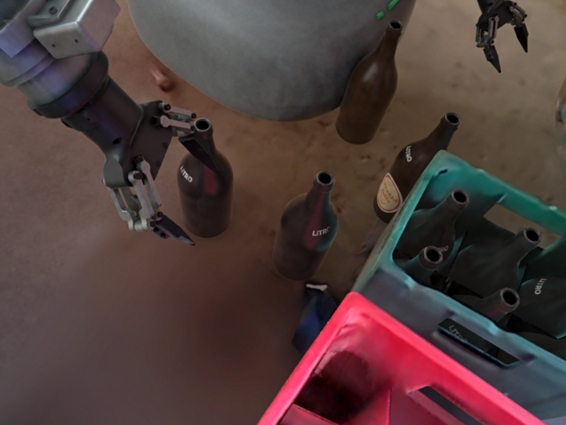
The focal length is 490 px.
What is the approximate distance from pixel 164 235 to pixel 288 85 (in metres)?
0.506

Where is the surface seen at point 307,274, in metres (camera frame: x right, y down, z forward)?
(0.042, 0.107, 0.844)

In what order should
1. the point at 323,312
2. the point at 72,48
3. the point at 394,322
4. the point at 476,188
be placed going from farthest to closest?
the point at 323,312
the point at 476,188
the point at 394,322
the point at 72,48

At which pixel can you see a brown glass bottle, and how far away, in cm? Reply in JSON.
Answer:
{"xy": [376, 67], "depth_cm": 86.7}

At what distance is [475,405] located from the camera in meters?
0.503

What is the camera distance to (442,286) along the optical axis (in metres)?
0.717

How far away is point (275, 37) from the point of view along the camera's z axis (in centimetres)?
82.6

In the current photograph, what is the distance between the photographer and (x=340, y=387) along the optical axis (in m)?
0.760

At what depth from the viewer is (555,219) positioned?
65.5 centimetres

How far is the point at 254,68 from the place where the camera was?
85.7 centimetres

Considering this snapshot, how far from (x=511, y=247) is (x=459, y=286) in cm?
10.1

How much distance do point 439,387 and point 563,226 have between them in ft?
0.977

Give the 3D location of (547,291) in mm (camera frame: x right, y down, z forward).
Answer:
(376, 112, 695)

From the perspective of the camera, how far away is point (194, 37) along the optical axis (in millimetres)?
870

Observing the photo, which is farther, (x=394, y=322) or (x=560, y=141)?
(x=560, y=141)

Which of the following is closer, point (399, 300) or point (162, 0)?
point (399, 300)

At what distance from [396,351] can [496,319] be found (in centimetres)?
17.5

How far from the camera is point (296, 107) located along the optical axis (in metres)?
0.930
